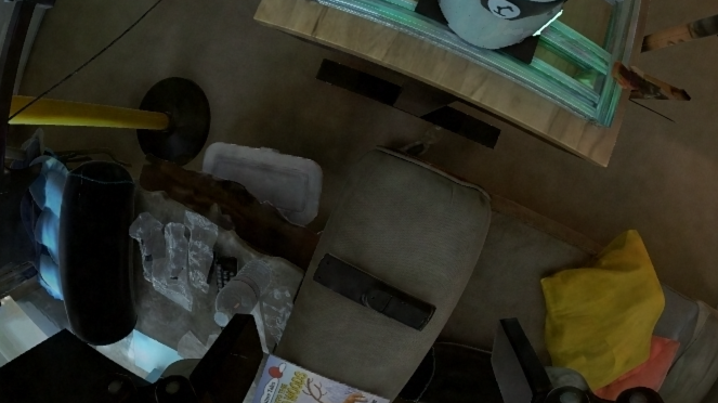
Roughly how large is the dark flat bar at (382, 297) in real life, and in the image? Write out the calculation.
Real size ≈ 18.8 cm
Edges: (318, 265), (429, 320)
Apparent size = √((429 - 318)² + (320 - 265)²) = 124 px
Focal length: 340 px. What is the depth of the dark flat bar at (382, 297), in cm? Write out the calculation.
Distance = focal length · real size / apparent size = 340 · 18.8 / 124 = 51.5 cm
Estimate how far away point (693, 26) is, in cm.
37.3
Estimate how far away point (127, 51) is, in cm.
106.2
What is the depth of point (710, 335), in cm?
94.7
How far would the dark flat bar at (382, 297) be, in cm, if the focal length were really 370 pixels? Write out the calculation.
Distance = focal length · real size / apparent size = 370 · 18.8 / 124 = 56.1 cm
